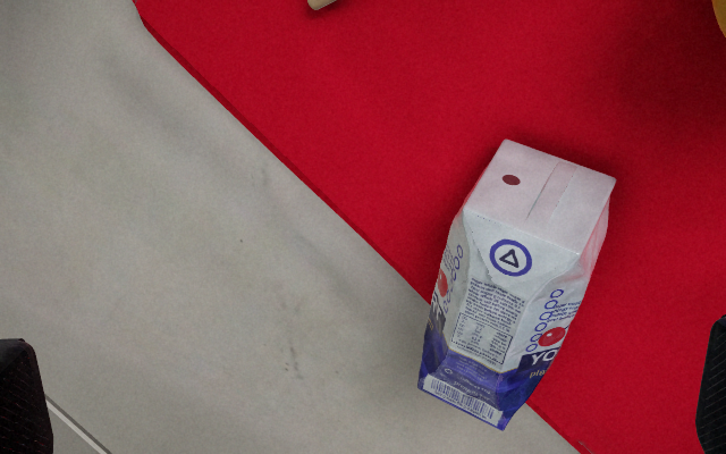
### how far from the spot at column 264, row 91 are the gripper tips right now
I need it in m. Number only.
0.24

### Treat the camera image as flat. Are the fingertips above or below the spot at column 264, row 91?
below

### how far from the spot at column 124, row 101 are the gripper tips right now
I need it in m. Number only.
0.31

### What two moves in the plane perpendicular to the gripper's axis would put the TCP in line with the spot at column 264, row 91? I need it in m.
0.04 to the left and 0.02 down

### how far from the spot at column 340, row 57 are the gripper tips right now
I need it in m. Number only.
0.21

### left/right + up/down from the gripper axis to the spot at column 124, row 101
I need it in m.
0.11 to the left and 0.04 down

